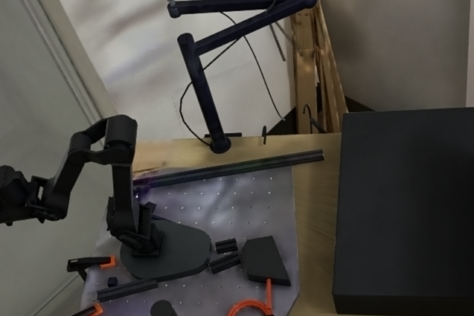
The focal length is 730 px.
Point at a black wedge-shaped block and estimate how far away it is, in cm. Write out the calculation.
Pixel: (261, 259)
Edge pixels: (245, 270), (281, 258)
Size in the image = √((281 - 245)² + (270 - 258)²) = 38 px
True size ≈ 7.9 cm
Depth = focal length · true size / size in the image = 730 · 7.9 / 38 = 151.8 cm
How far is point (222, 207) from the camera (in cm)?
166.2
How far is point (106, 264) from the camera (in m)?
1.640
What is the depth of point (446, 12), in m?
2.016
